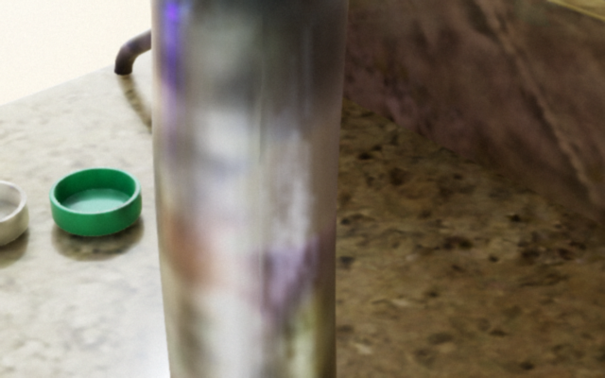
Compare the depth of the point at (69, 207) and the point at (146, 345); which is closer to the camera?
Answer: The point at (146, 345).
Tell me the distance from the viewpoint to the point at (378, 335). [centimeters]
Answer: About 42.1cm.
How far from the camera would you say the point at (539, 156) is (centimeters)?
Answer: About 48.2cm.
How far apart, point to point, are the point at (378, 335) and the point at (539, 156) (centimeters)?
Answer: About 10.4cm.
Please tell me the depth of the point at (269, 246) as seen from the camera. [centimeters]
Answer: About 30.7cm.
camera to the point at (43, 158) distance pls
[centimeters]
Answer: About 52.0cm.
